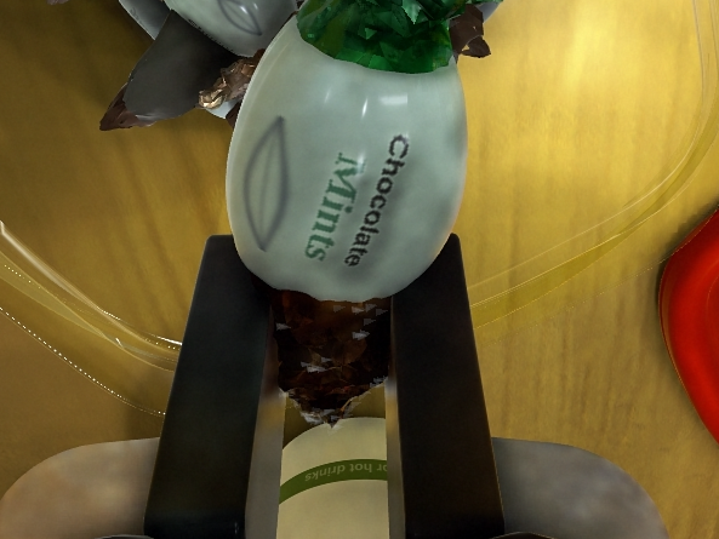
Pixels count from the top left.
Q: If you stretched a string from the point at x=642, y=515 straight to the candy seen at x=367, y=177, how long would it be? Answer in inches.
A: About 1.3 in.
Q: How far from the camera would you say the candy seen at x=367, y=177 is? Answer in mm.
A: About 67 mm.
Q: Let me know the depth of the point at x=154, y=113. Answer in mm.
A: About 149 mm.
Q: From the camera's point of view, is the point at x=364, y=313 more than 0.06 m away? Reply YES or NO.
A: YES.
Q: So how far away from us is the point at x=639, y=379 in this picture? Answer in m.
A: About 0.252 m.
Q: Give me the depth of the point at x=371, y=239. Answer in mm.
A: About 71 mm.
